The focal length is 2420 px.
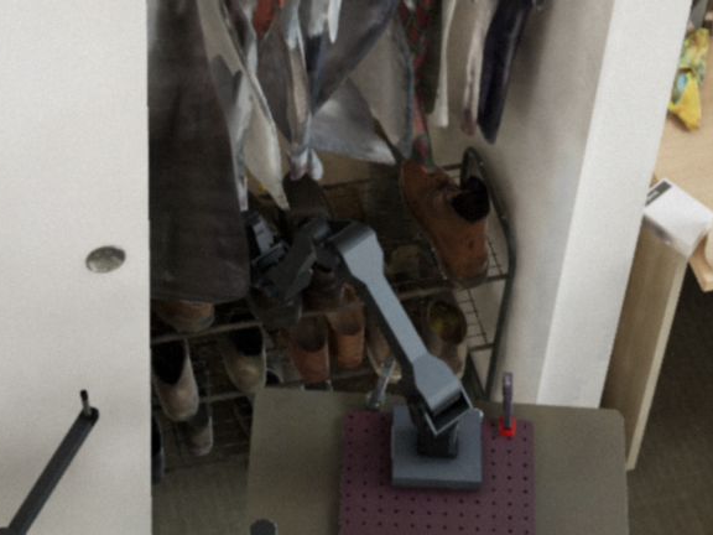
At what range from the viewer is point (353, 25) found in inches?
152.67

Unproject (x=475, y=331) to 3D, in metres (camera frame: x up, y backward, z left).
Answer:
(-0.125, -4.740, -0.234)

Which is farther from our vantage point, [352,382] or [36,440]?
[352,382]

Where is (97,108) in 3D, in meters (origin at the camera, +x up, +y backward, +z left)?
(0.232, -3.522, 0.378)

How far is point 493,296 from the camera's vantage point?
4570 mm

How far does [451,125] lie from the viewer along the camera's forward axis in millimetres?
4663

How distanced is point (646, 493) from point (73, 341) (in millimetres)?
1362

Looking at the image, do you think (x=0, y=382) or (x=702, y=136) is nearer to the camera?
(x=0, y=382)

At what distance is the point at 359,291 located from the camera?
3734 mm

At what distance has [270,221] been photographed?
171.70 inches

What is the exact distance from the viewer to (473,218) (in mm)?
4377

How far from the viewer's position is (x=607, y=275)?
4160mm

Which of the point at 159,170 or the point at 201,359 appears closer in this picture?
the point at 159,170

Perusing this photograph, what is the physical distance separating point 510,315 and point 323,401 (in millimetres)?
657

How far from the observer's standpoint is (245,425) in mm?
4767

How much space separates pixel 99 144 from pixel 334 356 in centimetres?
102.7

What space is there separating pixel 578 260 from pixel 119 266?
31.75 inches
